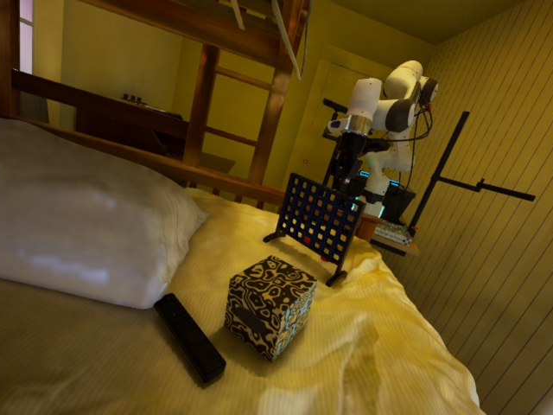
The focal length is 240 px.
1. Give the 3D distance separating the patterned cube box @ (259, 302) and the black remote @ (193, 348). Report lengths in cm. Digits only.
11.6
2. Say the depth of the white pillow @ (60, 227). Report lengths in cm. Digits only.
42.2
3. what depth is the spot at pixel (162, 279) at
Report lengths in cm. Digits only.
41.8
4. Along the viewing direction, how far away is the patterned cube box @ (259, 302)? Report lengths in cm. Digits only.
39.7
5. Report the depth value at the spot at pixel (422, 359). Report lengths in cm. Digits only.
45.6
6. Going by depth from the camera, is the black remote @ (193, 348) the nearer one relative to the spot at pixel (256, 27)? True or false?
True.
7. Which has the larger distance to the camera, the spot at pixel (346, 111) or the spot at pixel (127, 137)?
spot at pixel (127, 137)
